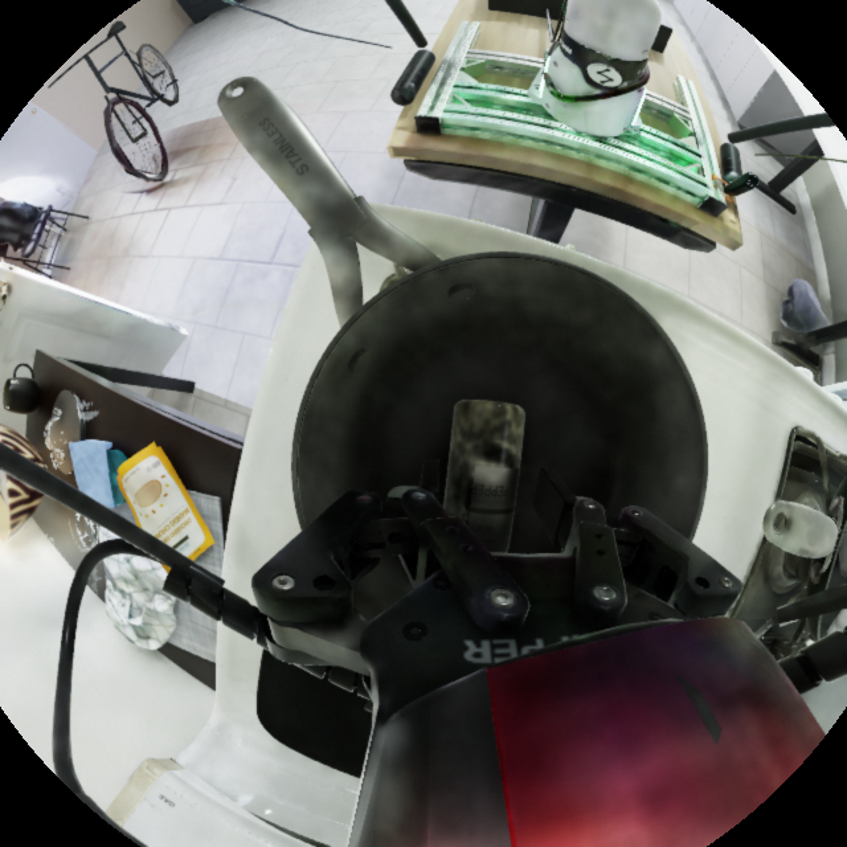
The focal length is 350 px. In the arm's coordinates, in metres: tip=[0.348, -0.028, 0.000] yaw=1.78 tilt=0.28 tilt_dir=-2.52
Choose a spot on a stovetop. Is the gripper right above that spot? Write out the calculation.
Stovetop: at (800, 430)
Spot straight below the gripper: (483, 473)
Offset right in the image ≈ 0.310 m
Offset up in the image ≈ 0.052 m
Image right, in the arm's axes = (cos(yaw), sin(yaw)) = (cos(1.78), sin(1.78)) = (-0.208, 0.978)
Image up, in the arm's axes = (-sin(yaw), cos(yaw)) = (-0.978, -0.208)
Move = offset right × image right + offset up × image up = 0.310 × (-0.208, 0.978) + 0.052 × (-0.978, -0.208) = (-0.115, 0.292) m
Target = tip + move = (0.348, -0.028) + (-0.115, 0.292) = (0.233, 0.264) m
Length of the move = √((-0.115)² + 0.292²) = 0.314 m
Lined up (within 0.02 m)? 0.314 ≥ 0.02, so no
